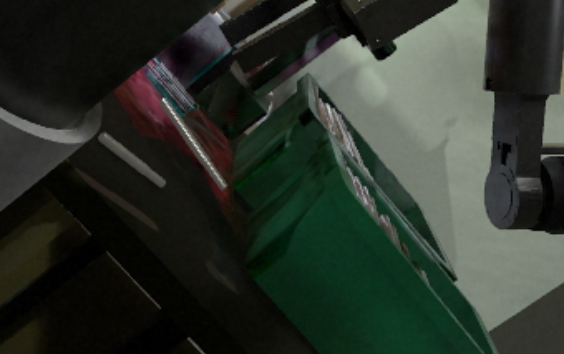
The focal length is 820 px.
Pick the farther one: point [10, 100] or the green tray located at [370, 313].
green tray located at [370, 313]
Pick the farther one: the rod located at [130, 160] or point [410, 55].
point [410, 55]
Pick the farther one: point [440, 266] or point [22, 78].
point [440, 266]
